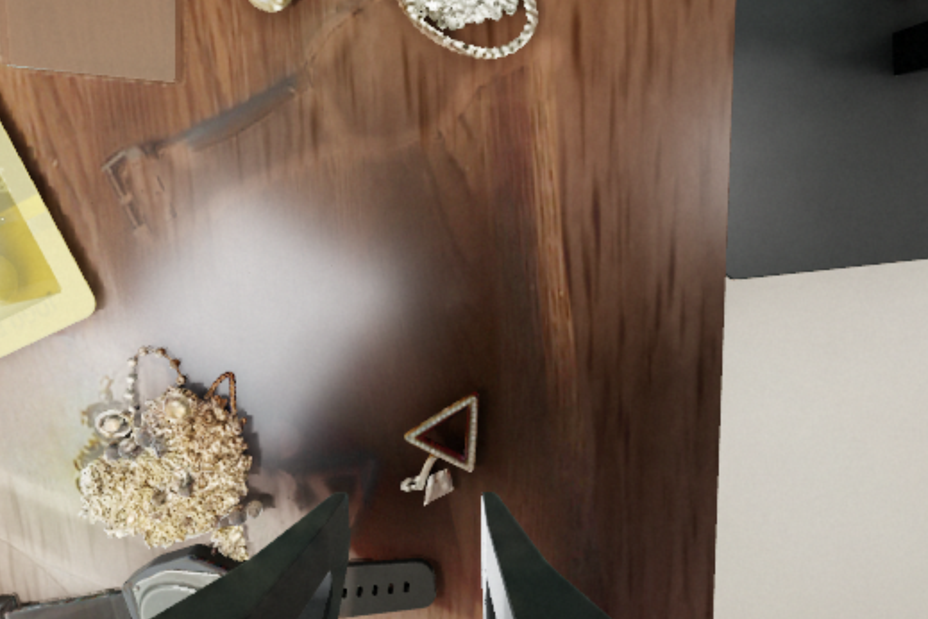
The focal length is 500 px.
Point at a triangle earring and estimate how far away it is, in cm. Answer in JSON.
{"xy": [442, 480], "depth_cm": 14.7}
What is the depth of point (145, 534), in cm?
15.4
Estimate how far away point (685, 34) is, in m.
0.130
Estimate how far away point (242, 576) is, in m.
0.068
